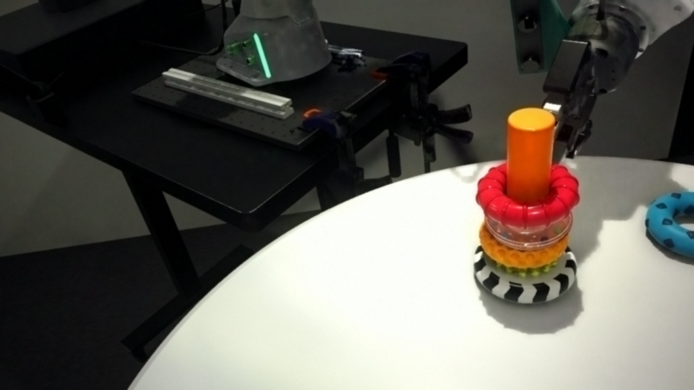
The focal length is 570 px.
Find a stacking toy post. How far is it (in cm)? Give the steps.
Position in the image: (531, 141)
Edge pixels: (507, 154), (552, 155)
Apparent size = √((552 − 507)² + (155 − 154)²) = 45 px
Real size ≈ 3.9 cm
Distance from the camera = focal length × real size ÷ apparent size = 570 × 3.9 ÷ 45 = 49.4 cm
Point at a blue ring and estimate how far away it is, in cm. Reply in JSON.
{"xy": [666, 205], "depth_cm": 63.0}
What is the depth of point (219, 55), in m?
1.218
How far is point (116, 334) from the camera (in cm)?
212.9
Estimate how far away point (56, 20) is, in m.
1.329
